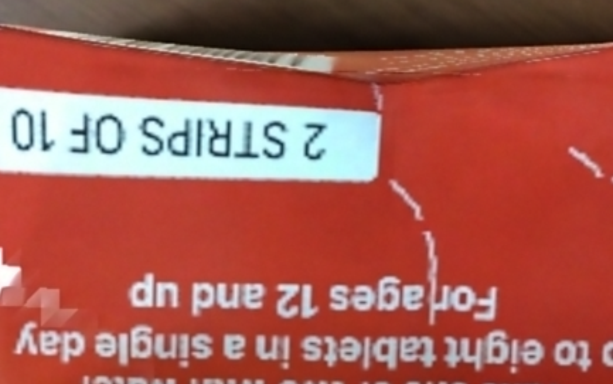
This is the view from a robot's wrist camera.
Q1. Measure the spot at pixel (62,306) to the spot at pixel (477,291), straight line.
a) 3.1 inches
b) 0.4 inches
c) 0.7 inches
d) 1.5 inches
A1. d) 1.5 inches

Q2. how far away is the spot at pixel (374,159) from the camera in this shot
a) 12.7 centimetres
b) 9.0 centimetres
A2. b) 9.0 centimetres

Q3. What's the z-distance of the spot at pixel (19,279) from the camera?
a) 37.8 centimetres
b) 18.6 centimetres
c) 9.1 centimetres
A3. c) 9.1 centimetres

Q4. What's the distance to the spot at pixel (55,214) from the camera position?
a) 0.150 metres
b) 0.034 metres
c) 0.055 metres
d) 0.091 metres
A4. d) 0.091 metres

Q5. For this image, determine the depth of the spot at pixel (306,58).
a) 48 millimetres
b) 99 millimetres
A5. b) 99 millimetres

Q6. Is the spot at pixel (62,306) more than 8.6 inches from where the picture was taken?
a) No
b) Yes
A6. a) No

